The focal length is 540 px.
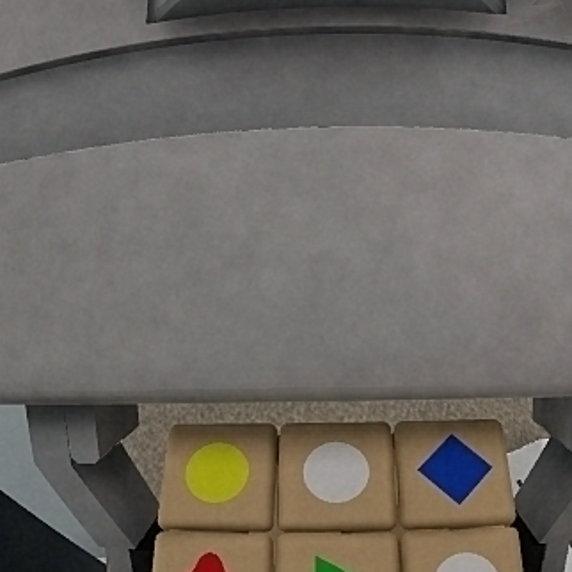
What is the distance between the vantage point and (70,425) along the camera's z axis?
86mm

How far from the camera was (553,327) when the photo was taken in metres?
0.071

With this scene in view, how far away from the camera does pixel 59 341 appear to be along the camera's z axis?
7.7 centimetres

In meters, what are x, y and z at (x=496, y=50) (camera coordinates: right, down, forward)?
(0.031, -0.037, 0.073)

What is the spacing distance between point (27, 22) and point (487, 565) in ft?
0.366

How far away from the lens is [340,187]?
7.3 centimetres

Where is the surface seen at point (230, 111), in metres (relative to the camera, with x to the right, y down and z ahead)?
(-0.008, -0.026, 0.077)

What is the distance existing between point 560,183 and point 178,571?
8.0 centimetres

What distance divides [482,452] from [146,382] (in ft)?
0.176

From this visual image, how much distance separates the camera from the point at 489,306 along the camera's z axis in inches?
2.81

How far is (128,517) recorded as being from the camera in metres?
0.091

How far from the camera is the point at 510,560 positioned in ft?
0.222

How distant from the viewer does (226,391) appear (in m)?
0.076

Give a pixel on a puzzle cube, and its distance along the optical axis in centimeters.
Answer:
[382, 551], 7.1 centimeters

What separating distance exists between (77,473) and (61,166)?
5.1 centimetres
